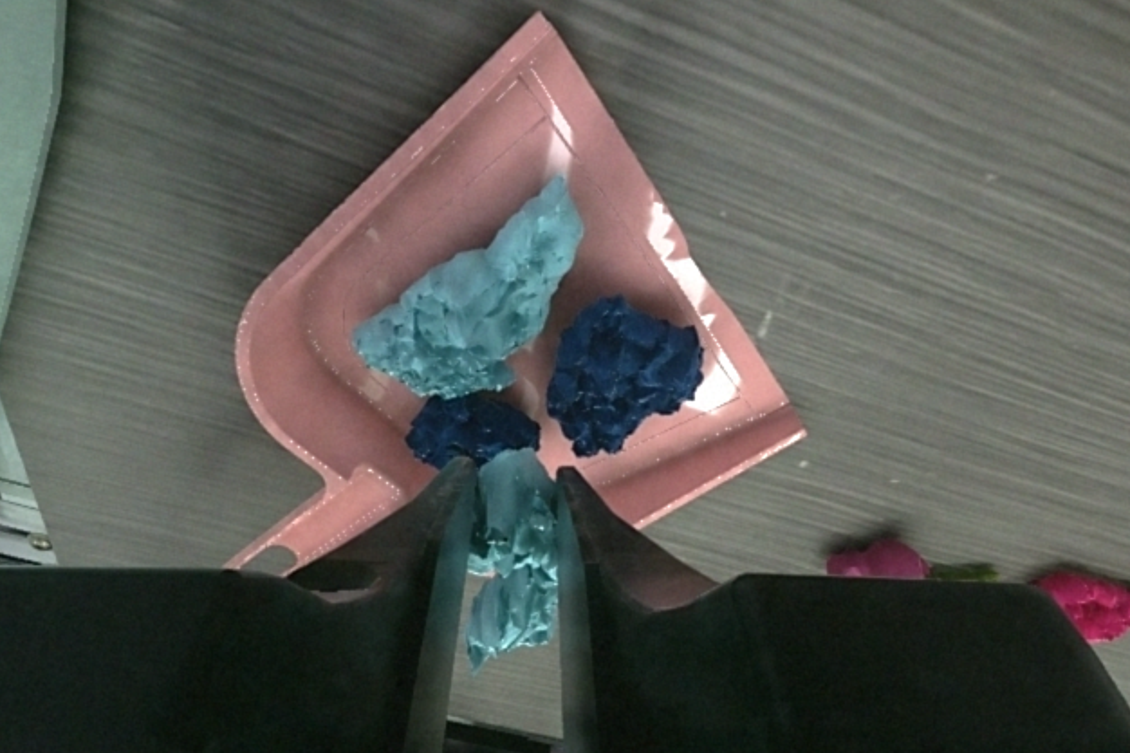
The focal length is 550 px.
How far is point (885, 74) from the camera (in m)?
0.125
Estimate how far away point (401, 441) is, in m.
0.199
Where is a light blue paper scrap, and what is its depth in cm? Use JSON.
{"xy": [511, 594], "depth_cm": 15.3}
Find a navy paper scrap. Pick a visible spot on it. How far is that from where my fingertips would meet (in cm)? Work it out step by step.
Where the fingertips would meet: at (517, 450), depth ≈ 14.1 cm
Navy paper scrap: at (616, 353), depth ≈ 15.2 cm
Forward = object depth - fingertip depth = 15.2 - 14.1 = 1.1 cm
Right of the fingertips ≈ 2.7 cm
Down from the fingertips ≈ -2.6 cm
Straight-line distance = √(forward² + right² + down²) = √(1.1² + 2.7² + (-2.6)²) = 3.9 cm
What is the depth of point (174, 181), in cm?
15.1
